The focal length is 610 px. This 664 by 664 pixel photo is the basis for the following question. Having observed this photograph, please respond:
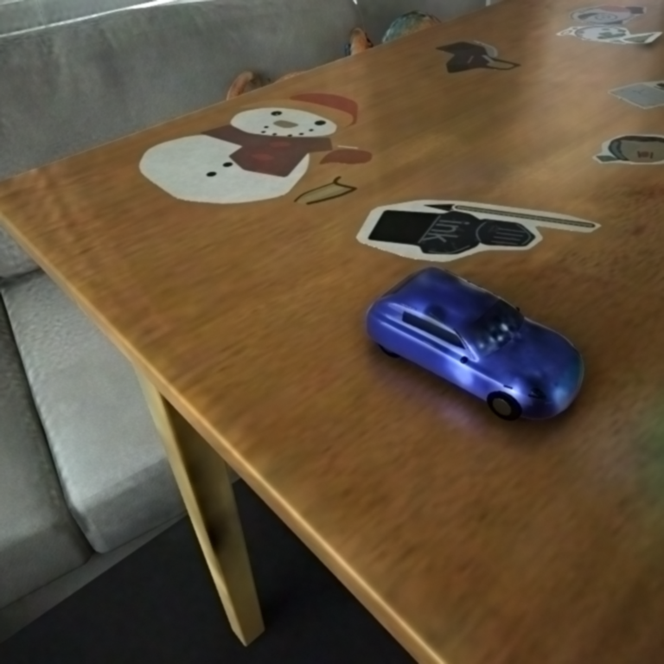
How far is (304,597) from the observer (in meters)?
0.663

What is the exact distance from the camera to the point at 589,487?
16.0 cm

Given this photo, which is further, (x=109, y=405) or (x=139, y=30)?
(x=139, y=30)

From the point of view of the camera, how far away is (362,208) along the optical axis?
0.274 m

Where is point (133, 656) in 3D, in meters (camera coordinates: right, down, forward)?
(-0.204, 0.334, 0.628)

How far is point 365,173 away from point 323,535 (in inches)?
7.67

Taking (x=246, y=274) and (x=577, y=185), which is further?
(x=577, y=185)

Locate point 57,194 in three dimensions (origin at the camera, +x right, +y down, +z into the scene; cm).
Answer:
(-13.6, -6.8, 30.2)

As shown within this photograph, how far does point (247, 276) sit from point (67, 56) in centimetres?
102.8

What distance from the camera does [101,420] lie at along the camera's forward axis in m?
0.894

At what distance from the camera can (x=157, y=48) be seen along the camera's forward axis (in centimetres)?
112.1

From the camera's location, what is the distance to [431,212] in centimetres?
26.8

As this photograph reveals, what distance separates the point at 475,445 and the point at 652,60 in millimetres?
340

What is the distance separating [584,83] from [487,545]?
319 millimetres

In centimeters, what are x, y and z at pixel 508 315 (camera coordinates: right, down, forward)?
(5.4, -0.5, 18.5)

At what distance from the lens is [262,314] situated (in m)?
0.222

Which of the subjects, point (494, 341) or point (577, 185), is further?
point (577, 185)

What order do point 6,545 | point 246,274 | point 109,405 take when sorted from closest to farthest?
point 246,274 < point 6,545 < point 109,405

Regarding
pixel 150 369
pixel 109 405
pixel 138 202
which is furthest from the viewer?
pixel 109 405

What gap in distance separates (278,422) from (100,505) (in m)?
0.728

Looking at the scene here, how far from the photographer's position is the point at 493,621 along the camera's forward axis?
136mm

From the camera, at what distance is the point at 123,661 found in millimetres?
625

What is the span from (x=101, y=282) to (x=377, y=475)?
0.468ft
